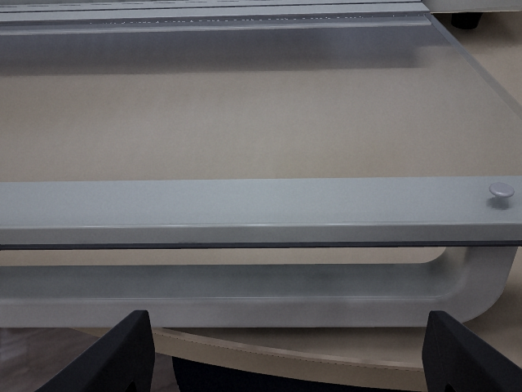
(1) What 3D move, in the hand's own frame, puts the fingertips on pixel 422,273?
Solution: 4 centimeters to the right, 2 centimeters down, 4 centimeters forward
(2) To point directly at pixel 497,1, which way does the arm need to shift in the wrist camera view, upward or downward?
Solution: Up
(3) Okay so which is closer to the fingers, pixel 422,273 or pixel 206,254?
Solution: Pixel 422,273
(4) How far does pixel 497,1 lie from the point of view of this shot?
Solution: 31 centimeters
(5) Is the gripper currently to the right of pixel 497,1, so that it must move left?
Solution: No
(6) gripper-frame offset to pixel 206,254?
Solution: 3 centimeters to the left, 4 centimeters down, 8 centimeters forward
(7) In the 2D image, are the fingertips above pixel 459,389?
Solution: Yes
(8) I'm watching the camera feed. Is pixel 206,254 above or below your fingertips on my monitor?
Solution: Above
